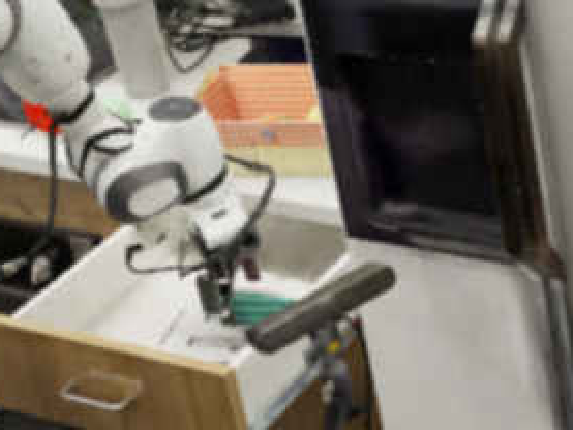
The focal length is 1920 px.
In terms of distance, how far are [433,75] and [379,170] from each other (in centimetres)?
17.4

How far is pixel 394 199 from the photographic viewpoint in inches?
93.79

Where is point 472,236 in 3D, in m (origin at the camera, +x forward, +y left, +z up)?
(2.285, -0.222, -0.026)

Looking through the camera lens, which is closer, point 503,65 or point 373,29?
point 503,65

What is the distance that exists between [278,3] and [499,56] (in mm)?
1207

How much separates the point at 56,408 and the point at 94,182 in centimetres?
33.9

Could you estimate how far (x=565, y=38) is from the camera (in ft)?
6.766

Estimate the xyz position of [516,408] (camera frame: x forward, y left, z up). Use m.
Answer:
(2.387, -0.285, -0.240)

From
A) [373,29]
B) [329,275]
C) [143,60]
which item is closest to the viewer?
[373,29]

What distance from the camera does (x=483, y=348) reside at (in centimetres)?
236.8

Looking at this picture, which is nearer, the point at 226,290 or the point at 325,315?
the point at 325,315

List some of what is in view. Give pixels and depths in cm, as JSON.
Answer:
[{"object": "shaker bottle", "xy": [123, 34], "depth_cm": 298.5}, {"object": "black electronic equipment", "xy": [253, 7], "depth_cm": 323.0}]

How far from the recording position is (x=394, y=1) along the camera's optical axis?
217.1 cm

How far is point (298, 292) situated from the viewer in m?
2.760

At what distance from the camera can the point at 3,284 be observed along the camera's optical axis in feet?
10.348

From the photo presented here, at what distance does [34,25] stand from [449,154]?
0.518 m

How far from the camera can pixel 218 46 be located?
3.176m

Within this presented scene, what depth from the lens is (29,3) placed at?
2276 mm
